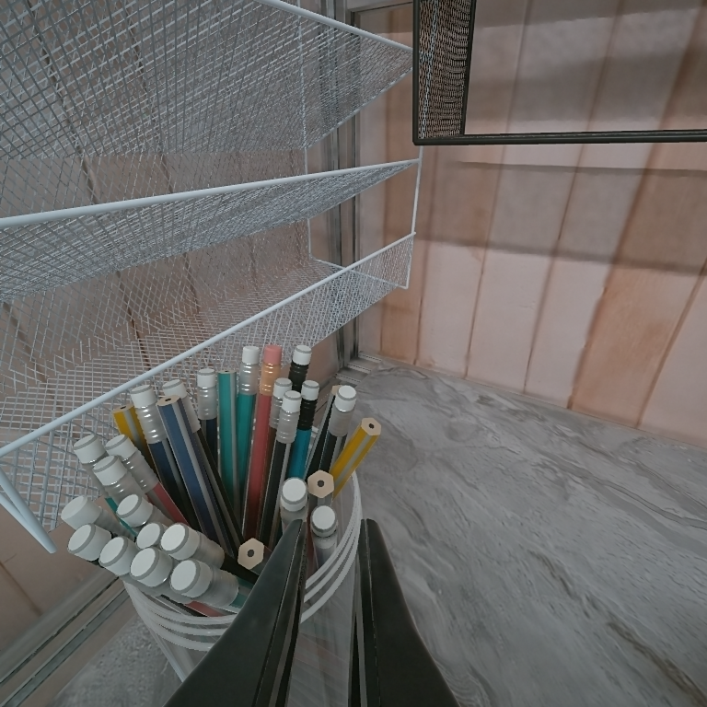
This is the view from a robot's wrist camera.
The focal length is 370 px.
Q1. Give the depth of the pencil seen at (328, 538) relative to the camera.
Options: 2.3 in | 12.9 in | 7.2 in | 4.1 in
A1. 4.1 in

Q2. Are the camera and the spot at pixel (642, 173) separated by more than 31 in?
Options: No | Yes
A2. No

Q3. Compute the depth of the spot at pixel (452, 612) in camera coordinates.
Options: 9.3 in | 4.1 in | 6.2 in | 13.9 in
A3. 9.3 in

